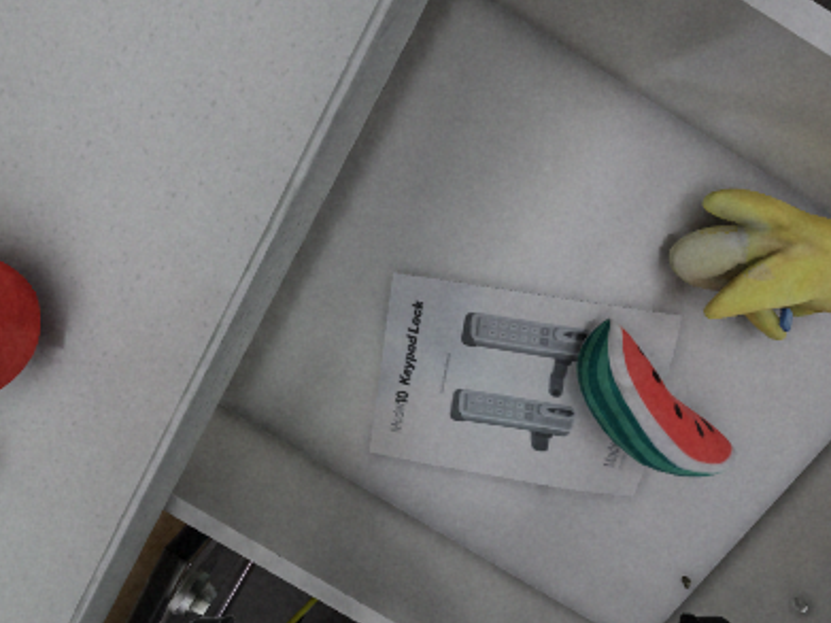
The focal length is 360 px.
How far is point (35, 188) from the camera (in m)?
0.122
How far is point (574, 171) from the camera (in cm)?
25.8
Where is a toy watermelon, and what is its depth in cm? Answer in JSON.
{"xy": [632, 419], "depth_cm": 23.2}
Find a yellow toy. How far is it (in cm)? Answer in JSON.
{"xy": [808, 256], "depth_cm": 20.2}
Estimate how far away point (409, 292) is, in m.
0.276
